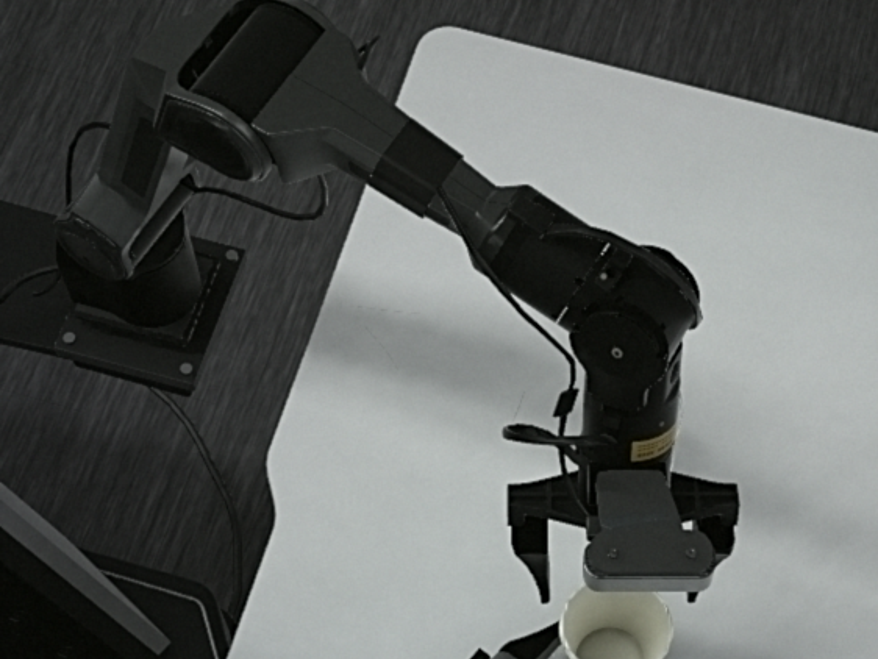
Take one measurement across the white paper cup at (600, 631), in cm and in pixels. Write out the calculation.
Physical size ~ 7.7 cm
Opposite edges: (561, 626), (671, 641)
Apparent size = sqrt((671 - 561)**2 + (641 - 626)**2) = 111 px
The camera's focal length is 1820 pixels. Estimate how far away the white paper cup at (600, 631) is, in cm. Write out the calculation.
Depth = focal length * physical size / apparent size = 1820 * 7.7 / 111 = 126.3 cm
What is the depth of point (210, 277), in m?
1.406
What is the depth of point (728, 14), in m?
2.487
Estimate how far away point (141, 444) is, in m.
2.192
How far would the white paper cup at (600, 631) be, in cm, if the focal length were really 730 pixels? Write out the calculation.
Depth = focal length * physical size / apparent size = 730 * 7.7 / 111 = 50.6 cm
